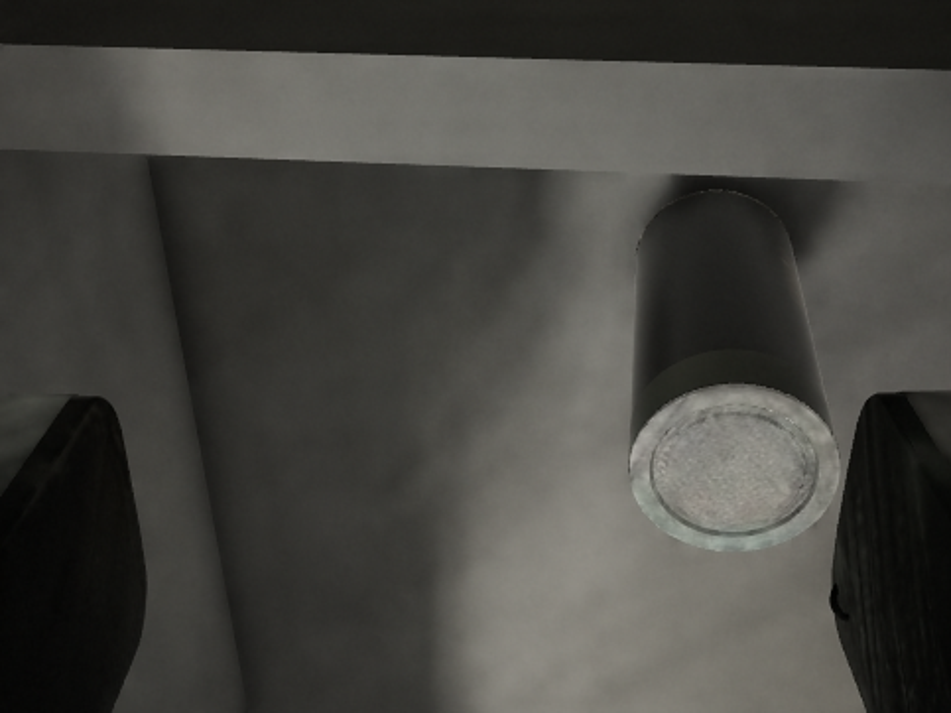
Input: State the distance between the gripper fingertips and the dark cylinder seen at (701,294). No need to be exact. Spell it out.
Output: sixteen centimetres
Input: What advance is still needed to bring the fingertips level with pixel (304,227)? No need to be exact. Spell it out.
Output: twenty-one centimetres
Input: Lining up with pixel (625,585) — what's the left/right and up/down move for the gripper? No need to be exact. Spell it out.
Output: four centimetres right and eighteen centimetres down
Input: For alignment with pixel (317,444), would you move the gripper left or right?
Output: left
